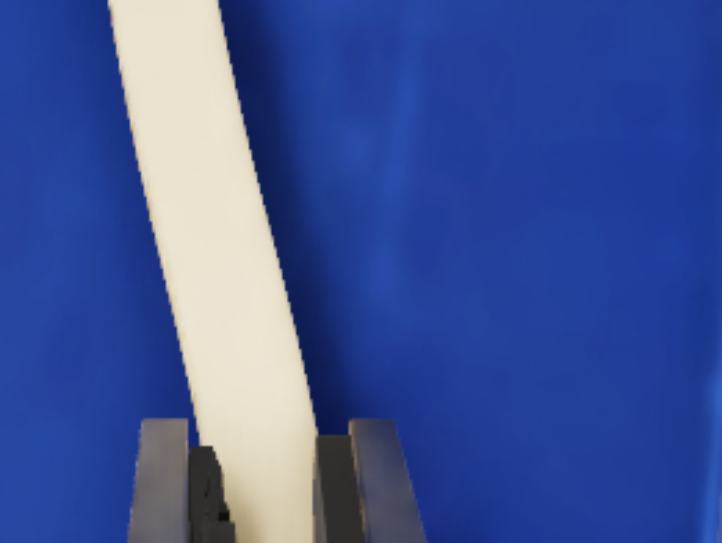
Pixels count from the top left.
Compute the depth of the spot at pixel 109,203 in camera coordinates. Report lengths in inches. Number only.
7.3
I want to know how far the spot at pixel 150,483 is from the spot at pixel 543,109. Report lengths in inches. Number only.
2.7
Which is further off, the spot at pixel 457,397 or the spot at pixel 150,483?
spot at pixel 457,397
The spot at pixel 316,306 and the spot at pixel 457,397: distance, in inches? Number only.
0.7
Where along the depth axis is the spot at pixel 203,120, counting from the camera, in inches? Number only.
6.5
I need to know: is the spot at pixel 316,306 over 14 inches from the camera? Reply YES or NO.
NO.
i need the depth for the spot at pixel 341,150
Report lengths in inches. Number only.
7.4
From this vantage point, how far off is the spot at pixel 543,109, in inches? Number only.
7.6
